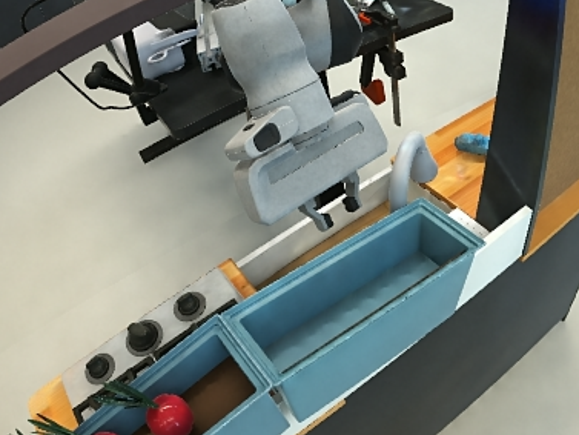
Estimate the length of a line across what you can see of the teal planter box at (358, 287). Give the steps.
Actual span ≈ 14.0 cm
Opposite edges: (331, 248), (402, 350)
Span in the image = √((402 − 331)² + (350 − 248)²) = 124 px
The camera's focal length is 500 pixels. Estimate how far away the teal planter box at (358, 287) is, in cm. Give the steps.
Depth = focal length × actual span ÷ span in the image = 500 × 14.0 ÷ 124 = 56.5 cm
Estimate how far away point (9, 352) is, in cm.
142.5
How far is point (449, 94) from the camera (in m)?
1.93
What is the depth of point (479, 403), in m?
1.17
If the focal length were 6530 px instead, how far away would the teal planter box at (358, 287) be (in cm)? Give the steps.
Depth = focal length × actual span ÷ span in the image = 6530 × 14.0 ÷ 124 = 737.3 cm
